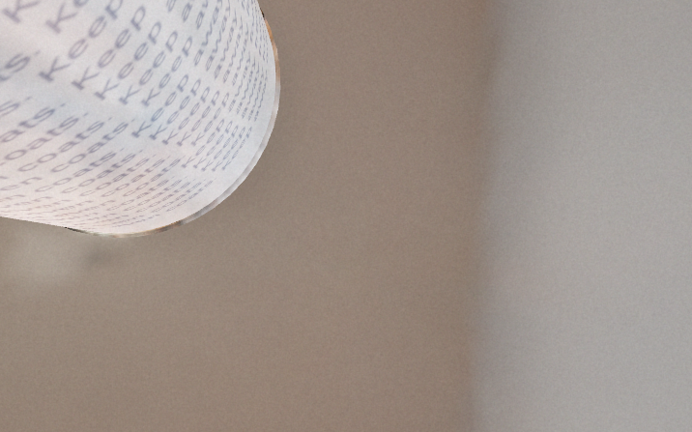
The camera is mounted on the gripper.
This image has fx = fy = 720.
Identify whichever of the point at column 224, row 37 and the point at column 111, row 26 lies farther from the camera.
the point at column 224, row 37
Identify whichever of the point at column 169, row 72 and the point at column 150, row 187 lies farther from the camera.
the point at column 150, row 187
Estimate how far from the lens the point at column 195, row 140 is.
84 mm
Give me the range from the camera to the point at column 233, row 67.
82 mm
